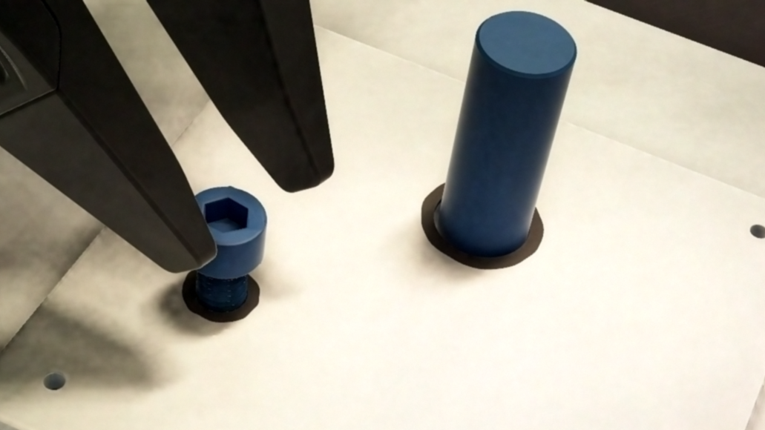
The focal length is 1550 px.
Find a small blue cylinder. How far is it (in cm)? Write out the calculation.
Pixel: (477, 199)
Edge pixels: (473, 255), (534, 12)
Span in the image = √((534 - 473)² + (255 - 12)²) = 251 px
True span ≈ 4.4 cm
Depth = focal length · true span / span in the image = 1550 · 4.4 / 251 = 27.2 cm
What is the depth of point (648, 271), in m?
0.269
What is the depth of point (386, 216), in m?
0.270
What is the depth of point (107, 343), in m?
0.245
